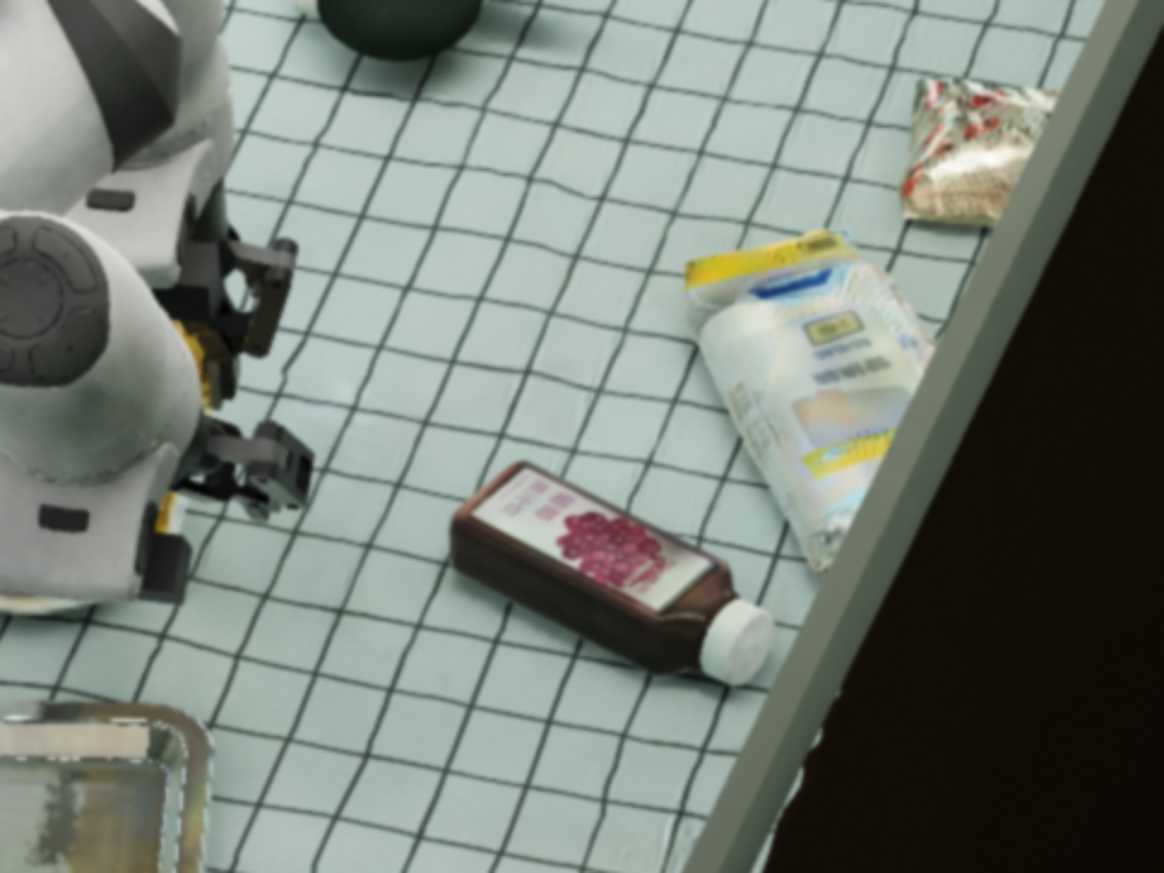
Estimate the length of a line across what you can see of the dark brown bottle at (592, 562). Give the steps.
True span ≈ 6.2 cm
Edge pixels: (560, 626), (620, 509)
Apparent span = √((620 - 560)² + (626 - 509)²) = 131 px
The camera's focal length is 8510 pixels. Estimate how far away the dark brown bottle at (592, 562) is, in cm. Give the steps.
Depth = focal length · true span / apparent span = 8510 · 6.2 / 131 = 402.8 cm
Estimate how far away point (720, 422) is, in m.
4.014
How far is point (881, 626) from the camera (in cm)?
244.1
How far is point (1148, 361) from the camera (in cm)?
271.3
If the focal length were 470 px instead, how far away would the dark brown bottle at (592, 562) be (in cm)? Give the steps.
Depth = focal length · true span / apparent span = 470 · 6.2 / 131 = 22.2 cm
